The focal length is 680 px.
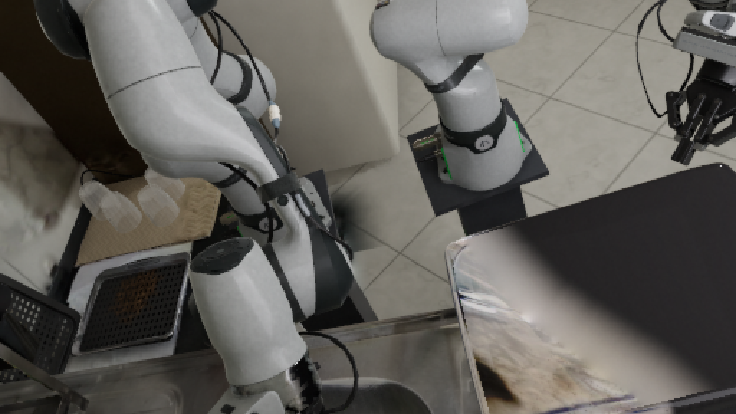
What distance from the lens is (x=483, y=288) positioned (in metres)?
0.684

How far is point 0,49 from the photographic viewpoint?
1603 mm

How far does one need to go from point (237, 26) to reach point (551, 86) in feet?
4.160

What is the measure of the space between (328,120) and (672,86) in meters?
1.297

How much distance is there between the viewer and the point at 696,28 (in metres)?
1.008

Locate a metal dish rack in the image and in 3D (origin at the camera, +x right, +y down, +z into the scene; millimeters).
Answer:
(53, 404), at (-574, 361, 1241)

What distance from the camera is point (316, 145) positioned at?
2.725 meters

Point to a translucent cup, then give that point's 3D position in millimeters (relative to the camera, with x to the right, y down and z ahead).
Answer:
(114, 200), at (-639, -16, 1712)

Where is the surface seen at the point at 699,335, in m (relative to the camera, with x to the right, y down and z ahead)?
(0.283, 0.110, 0.579)

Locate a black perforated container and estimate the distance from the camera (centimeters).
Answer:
[23, 344], 115.4 centimeters

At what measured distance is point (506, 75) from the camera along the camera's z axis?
288.0 cm

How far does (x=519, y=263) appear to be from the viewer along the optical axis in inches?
27.08

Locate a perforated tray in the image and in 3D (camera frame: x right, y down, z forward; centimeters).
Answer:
(150, 266), at (-52.0, 14.3, 162.3)

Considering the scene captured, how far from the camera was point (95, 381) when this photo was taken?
128.7 cm

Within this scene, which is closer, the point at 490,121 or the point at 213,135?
the point at 213,135

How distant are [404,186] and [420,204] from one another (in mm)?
128

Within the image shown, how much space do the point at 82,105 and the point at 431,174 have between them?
952 millimetres

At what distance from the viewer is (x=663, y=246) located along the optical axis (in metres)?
0.646

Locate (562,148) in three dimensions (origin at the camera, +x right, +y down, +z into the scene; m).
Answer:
(0.721, -0.215, 2.513)

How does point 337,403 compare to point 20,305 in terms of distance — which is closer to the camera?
point 337,403
